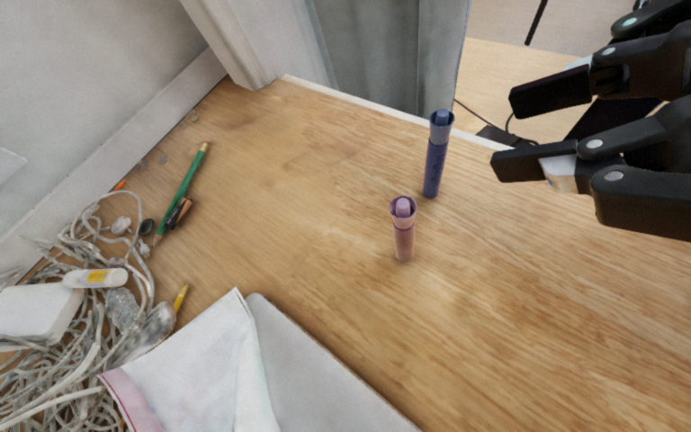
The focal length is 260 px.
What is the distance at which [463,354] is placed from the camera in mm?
228

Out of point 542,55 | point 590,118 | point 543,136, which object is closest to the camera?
point 590,118

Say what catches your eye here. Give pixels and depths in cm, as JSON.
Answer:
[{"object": "small lip balm tube", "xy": [112, 276], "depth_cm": 30.8}, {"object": "purple marker", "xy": [405, 248], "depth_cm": 22.9}, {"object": "tangled white cables", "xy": [37, 400], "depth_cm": 22.6}, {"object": "white bag", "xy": [205, 376], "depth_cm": 22.7}, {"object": "blue marker", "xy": [429, 190], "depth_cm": 27.9}]

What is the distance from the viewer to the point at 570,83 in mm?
142

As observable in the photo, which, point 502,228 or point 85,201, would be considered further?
point 85,201

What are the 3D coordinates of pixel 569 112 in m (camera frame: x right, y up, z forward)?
(0.967, 0.445, 1.106)

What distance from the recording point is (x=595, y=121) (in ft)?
2.18

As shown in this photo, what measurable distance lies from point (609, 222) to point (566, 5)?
199.7 cm

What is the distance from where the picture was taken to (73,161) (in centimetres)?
37.8

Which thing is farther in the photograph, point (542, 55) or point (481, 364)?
point (542, 55)

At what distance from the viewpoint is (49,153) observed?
35.4cm

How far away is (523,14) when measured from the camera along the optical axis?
1.41m

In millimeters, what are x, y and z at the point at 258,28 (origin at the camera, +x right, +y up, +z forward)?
(-131, 284, 388)

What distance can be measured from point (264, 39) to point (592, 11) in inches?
72.31

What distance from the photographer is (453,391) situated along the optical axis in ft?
0.72

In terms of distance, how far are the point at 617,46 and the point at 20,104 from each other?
0.57 m

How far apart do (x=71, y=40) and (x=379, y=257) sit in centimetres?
47.1

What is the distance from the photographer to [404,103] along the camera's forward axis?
554mm
